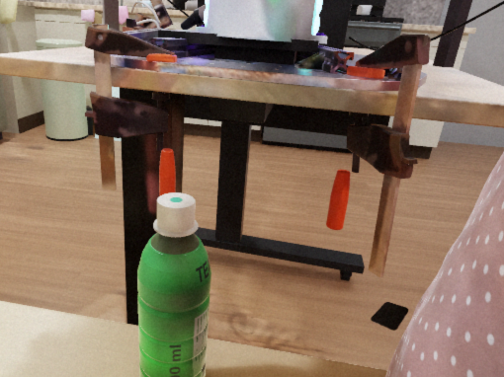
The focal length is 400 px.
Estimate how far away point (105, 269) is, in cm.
135.9
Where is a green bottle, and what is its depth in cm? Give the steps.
Location: (175, 315)
Edges: (138, 326), (208, 326)
Size in pixels = 208 - 138 = 70 px
Actual size ≈ 6.0 cm
Depth = focal length × actual size / size in pixels = 400 × 6.0 / 70 = 34.3 cm
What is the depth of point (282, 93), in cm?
46.1
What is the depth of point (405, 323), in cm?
119.7
